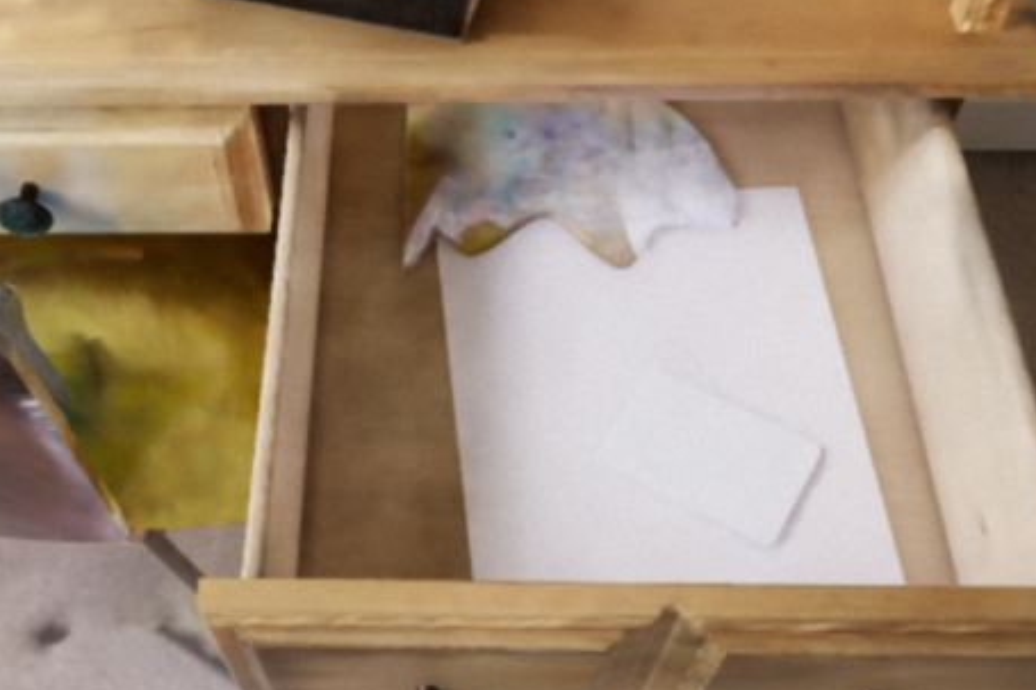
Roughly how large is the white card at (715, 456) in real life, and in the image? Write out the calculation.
Actual span: about 9.4 cm
Endpoints: (623, 409), (796, 498)
Apparent span = sqrt((796 - 623)^2 + (498 - 409)^2) = 195 px
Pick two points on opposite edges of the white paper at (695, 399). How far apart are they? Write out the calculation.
Actual span: about 20.9 cm
Endpoints: (457, 426), (851, 383)
Apparent span = sqrt((851 - 457)^2 + (426 - 383)^2) = 396 px
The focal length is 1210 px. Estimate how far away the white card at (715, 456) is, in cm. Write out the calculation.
Depth = focal length * actual span / apparent span = 1210 * 9.4 / 195 = 58.3 cm
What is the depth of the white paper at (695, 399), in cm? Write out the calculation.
Depth = focal length * actual span / apparent span = 1210 * 20.9 / 396 = 63.9 cm
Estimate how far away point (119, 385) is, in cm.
75.2
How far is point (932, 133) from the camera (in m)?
0.608
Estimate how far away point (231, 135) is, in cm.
62.2
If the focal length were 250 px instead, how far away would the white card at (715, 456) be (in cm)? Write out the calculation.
Depth = focal length * actual span / apparent span = 250 * 9.4 / 195 = 12.1 cm
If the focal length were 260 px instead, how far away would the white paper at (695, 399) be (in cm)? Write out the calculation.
Depth = focal length * actual span / apparent span = 260 * 20.9 / 396 = 13.7 cm
